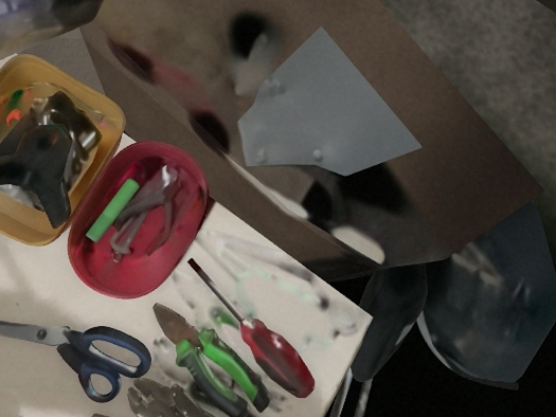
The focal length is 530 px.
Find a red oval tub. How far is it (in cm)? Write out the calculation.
Location: (106, 272)
Edge pixels: (94, 290), (183, 150)
Size in the image = sqrt((183 - 94)**2 + (290 - 150)**2) = 166 px
True size ~ 18.4 cm
Distance = focal length * true size / size in the image = 530 * 18.4 / 166 = 58.7 cm
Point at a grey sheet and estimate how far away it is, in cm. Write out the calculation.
Location: (342, 138)
Edge pixels: (268, 77), (349, 174)
Size in the image = sqrt((349 - 268)**2 + (174 - 77)**2) = 126 px
True size ~ 16.6 cm
Distance = focal length * true size / size in the image = 530 * 16.6 / 126 = 69.8 cm
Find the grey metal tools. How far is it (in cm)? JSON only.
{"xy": [132, 221], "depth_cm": 61.4}
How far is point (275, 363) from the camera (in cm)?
56.7
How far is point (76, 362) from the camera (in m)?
0.576
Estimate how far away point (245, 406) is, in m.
0.584
